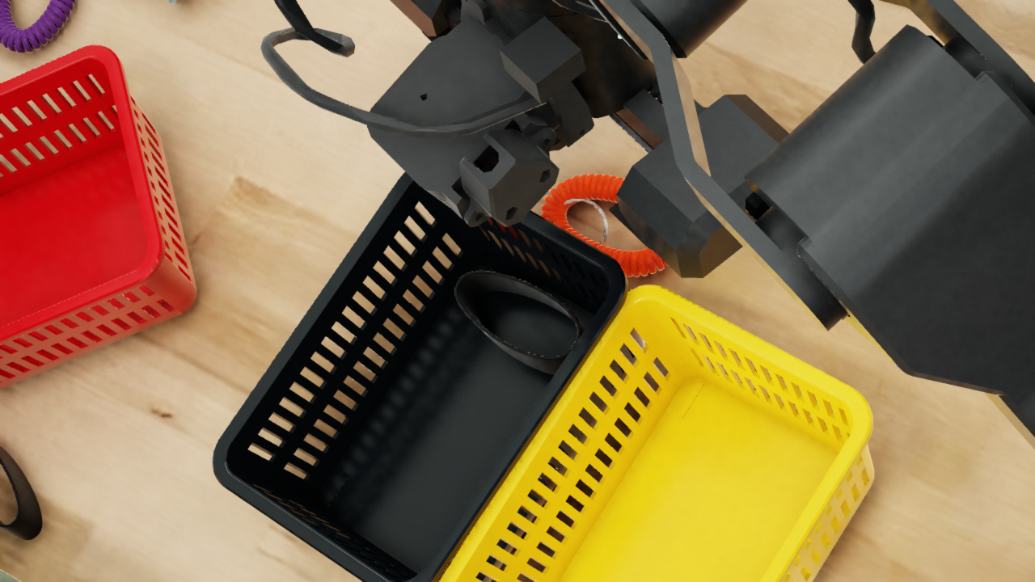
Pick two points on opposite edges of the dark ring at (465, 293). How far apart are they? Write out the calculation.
Physical size ≈ 2.8 cm
Edge pixels: (495, 343), (535, 285)
Size in the image = sqrt((535 - 495)^2 + (343 - 285)^2) = 70 px
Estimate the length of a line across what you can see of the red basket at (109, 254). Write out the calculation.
Physical size ≈ 11.9 cm
Edge pixels: (33, 68), (100, 347)
Size in the image = sqrt((100 - 33)^2 + (347 - 68)^2) = 287 px
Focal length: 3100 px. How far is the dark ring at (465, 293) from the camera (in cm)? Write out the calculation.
Distance from the camera = focal length * physical size / size in the image = 3100 * 2.8 / 70 = 124.0 cm
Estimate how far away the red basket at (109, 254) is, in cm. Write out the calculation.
Distance from the camera = focal length * physical size / size in the image = 3100 * 11.9 / 287 = 128.5 cm
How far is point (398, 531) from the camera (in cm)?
122.3
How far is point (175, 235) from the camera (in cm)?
129.0
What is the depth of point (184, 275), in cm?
130.1
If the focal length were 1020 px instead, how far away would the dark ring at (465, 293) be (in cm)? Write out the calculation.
Distance from the camera = focal length * physical size / size in the image = 1020 * 2.8 / 70 = 40.8 cm
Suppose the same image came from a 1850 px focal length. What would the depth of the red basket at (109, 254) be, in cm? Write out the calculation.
Distance from the camera = focal length * physical size / size in the image = 1850 * 11.9 / 287 = 76.7 cm
